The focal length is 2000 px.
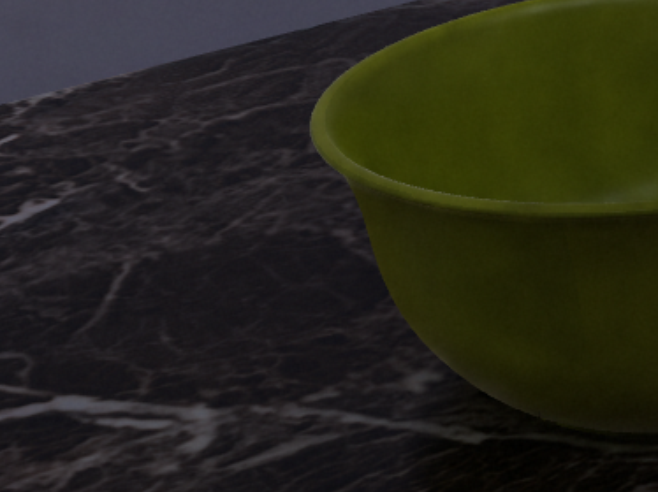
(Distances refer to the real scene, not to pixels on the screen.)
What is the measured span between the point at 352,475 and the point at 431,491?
0.60 inches

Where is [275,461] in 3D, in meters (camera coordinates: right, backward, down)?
(-0.009, -0.342, 0.037)

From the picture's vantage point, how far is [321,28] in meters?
0.573

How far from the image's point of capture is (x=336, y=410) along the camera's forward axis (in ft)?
1.167

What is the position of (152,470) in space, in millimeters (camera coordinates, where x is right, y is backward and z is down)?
(-30, -345, 39)

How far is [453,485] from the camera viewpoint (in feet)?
1.070

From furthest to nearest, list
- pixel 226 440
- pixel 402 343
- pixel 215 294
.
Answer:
pixel 215 294 → pixel 402 343 → pixel 226 440

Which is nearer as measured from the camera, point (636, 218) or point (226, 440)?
point (636, 218)

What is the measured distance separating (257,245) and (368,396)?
0.080 m

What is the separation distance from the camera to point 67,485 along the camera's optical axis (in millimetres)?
344

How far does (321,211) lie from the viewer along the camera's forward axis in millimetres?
443

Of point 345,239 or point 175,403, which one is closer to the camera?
point 175,403

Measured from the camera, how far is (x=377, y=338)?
380 mm

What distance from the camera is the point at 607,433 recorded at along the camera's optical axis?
334mm

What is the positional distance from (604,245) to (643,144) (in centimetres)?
10.0

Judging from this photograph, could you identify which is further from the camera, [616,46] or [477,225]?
[616,46]

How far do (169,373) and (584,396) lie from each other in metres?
0.094

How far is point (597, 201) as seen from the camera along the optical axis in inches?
15.42

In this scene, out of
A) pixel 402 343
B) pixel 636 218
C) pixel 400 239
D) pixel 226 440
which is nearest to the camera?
pixel 636 218

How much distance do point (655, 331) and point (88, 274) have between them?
0.161 meters

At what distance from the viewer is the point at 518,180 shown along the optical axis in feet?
1.276

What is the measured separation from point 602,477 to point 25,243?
0.573 feet

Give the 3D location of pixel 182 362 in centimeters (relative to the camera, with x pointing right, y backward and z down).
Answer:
(-2.8, -38.2, 2.2)
